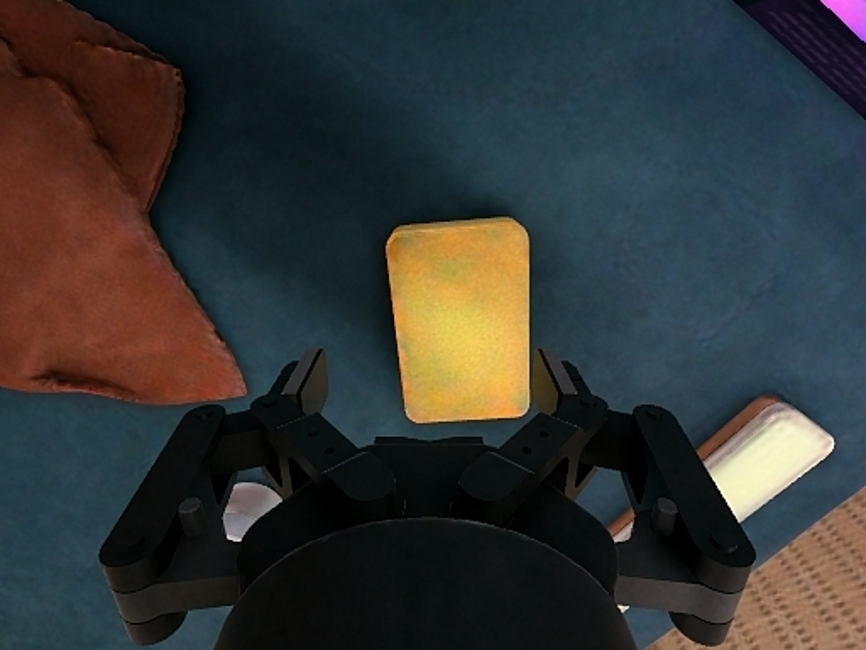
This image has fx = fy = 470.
Lining my fingers up with the yellow sponge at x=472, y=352 takes a sideways move of 2.2 centimetres to the right.
Seen from the wrist camera, the point at x=378, y=329 is offset from the fingertips by 3.1 centimetres to the left.
From the hand's current position, the point at x=660, y=322 is to the right.
The remaining forward travel before the fingers are even with the point at x=378, y=329 is 7.6 centimetres.
